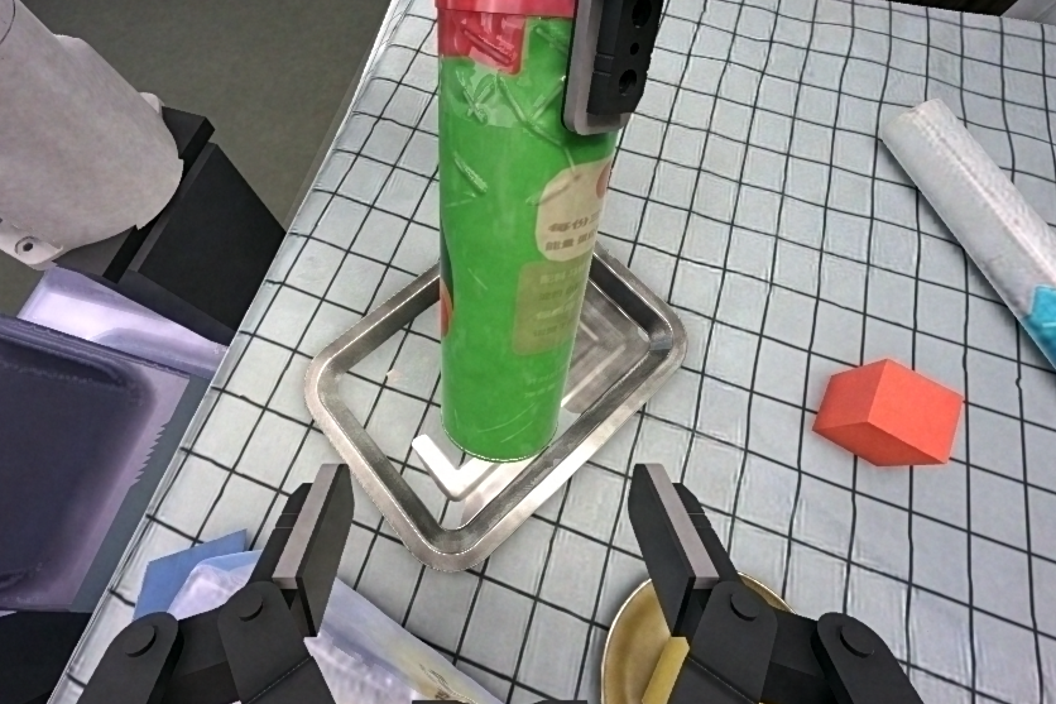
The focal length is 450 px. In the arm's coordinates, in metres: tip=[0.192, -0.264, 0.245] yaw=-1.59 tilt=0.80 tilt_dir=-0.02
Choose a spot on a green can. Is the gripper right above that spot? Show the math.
Green can: pixel (531, 258)
Where the gripper would land: (486, 476)
Gap right in the picture: about 0.015 m
Gap up in the picture: about 0.072 m
Picture right, in the arm's axes = (cos(yaw), sin(yaw)) = (cos(-1.59), sin(-1.59)) = (-0.019, -1.000)
Picture up, in the arm's axes = (-sin(yaw), cos(yaw)) = (1.000, -0.019)
Move = gap right * picture right + gap up * picture up = 0.015 * (-0.019, -1.000) + 0.072 * (1.000, -0.019) = (0.072, -0.016) m
Goal = tip + move = (0.192, -0.264) + (0.072, -0.016) = (0.264, -0.280) m
Length of the move = sqrt(0.072^2 + (-0.016)^2) = 0.074 m
Lined up (within 0.02 m)? 0.074 >= 0.02, so no
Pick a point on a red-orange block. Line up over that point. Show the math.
Red-orange block: pixel (921, 427)
Where the gripper would land: (486, 476)
Gap right in the picture: about 0.271 m
Gap up in the picture: about 0.027 m
Picture right, in the arm's axes = (cos(yaw), sin(yaw)) = (cos(-1.59), sin(-1.59)) = (-0.019, -1.000)
Picture up, in the arm's axes = (-sin(yaw), cos(yaw)) = (1.000, -0.019)
Move = gap right * picture right + gap up * picture up = 0.271 * (-0.019, -1.000) + 0.027 * (1.000, -0.019) = (0.022, -0.272) m
Goal = tip + move = (0.192, -0.264) + (0.022, -0.272) = (0.214, -0.536) m
Length of the move = sqrt(0.022^2 + (-0.272)^2) = 0.273 m
Already lined up (within 0.02 m)? 0.273 >= 0.02, so no
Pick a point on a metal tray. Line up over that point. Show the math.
Metal tray: pixel (619, 374)
Where the gripper would land: (486, 476)
Gap right in the picture: about 0.102 m
Gap up in the picture: about 0.072 m
Picture right, in the arm's axes = (cos(yaw), sin(yaw)) = (cos(-1.59), sin(-1.59)) = (-0.019, -1.000)
Picture up, in the arm's axes = (-sin(yaw), cos(yaw)) = (1.000, -0.019)
Move = gap right * picture right + gap up * picture up = 0.102 * (-0.019, -1.000) + 0.072 * (1.000, -0.019) = (0.070, -0.103) m
Goal = tip + move = (0.192, -0.264) + (0.070, -0.103) = (0.262, -0.367) m
Length of the move = sqrt(0.070^2 + (-0.103)^2) = 0.125 m
Already lined up (within 0.02 m)? 0.125 >= 0.02, so no
